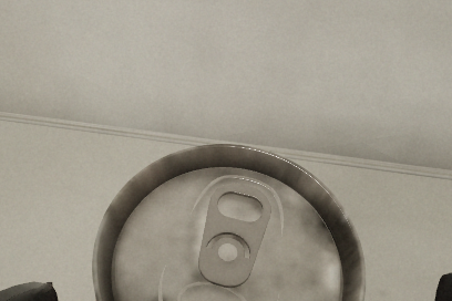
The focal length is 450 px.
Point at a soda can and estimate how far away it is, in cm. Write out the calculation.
Pixel: (219, 281)
Edge pixels: (91, 273), (365, 273)
Span in pixels = 365 - 91 = 274 px
Physical span ≈ 5.4 cm
Depth = focal length × physical span / span in pixels = 450 × 5.4 / 274 = 8.9 cm
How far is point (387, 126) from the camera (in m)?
0.265
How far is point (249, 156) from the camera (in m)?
0.109
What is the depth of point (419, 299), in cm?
23.6
